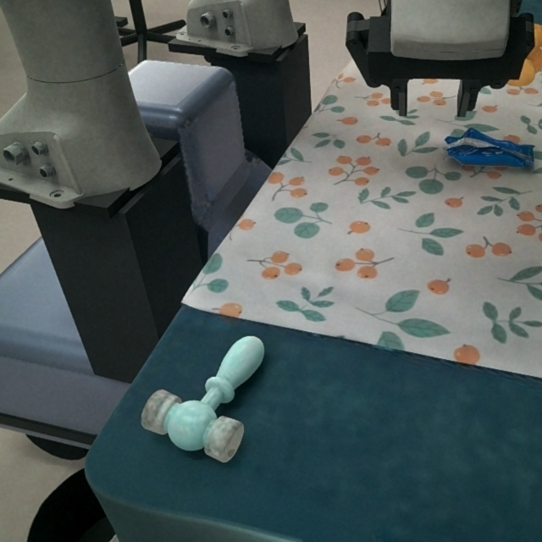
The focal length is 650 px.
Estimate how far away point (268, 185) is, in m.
0.831
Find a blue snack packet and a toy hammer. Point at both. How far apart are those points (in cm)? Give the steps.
Blue snack packet: at (494, 149), depth ≈ 85.5 cm
Toy hammer: at (157, 415), depth ≈ 50.5 cm
Gap in the image plane ≈ 43.1 cm
Depth gap = 85.5 − 50.5 = 35.0 cm
Distance = √(gap in the image plane² + depth gap²) = √(43.1² + 35.0²) = 55.5 cm
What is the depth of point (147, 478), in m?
0.502
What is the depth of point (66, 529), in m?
1.056
